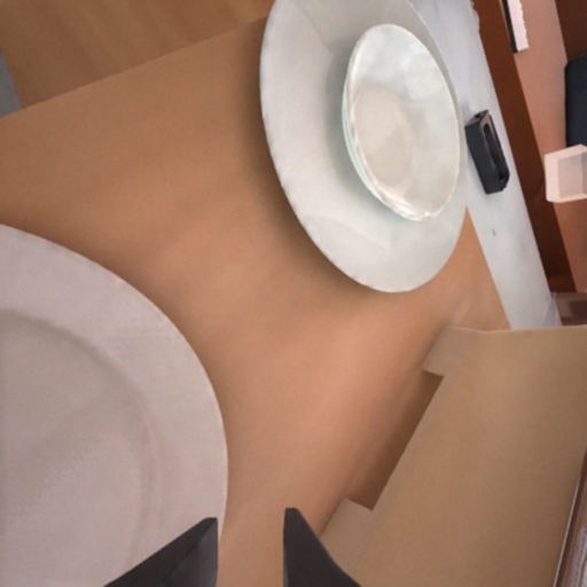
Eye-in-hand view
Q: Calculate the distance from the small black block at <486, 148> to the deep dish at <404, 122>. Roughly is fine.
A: 23 cm
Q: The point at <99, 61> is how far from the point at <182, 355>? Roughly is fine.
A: 106 cm
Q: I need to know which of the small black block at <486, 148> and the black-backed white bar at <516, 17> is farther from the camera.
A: the black-backed white bar
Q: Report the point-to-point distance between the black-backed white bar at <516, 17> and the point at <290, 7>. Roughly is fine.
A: 79 cm
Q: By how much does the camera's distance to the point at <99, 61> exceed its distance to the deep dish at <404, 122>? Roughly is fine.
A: 59 cm
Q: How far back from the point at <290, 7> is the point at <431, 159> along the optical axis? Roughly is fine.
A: 10 cm
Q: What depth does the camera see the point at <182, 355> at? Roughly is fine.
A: 18 cm
